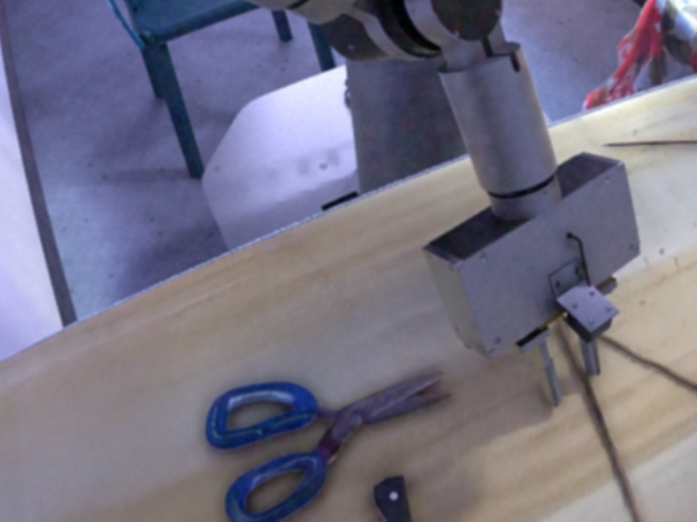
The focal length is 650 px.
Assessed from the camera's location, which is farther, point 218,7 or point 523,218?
point 218,7

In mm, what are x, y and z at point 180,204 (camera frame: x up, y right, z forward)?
(137, -389, 1478)

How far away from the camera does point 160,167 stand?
1.54m

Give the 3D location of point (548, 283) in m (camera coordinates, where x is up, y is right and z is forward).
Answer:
(-0.013, 0.130, 0.407)

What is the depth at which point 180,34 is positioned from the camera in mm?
1181

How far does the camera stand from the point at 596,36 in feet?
5.54

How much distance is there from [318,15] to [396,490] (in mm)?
318

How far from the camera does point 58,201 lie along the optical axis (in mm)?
1522

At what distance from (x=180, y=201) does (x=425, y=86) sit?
937 millimetres

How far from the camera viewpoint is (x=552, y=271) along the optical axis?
405mm

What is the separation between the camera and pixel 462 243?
39.4 cm

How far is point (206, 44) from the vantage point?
1.77m

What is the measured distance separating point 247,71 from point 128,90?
13.43 inches

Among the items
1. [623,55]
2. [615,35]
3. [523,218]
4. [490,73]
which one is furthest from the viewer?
[615,35]

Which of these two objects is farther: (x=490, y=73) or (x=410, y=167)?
(x=410, y=167)

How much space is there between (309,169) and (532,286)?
2.169 feet

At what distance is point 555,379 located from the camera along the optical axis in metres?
0.46
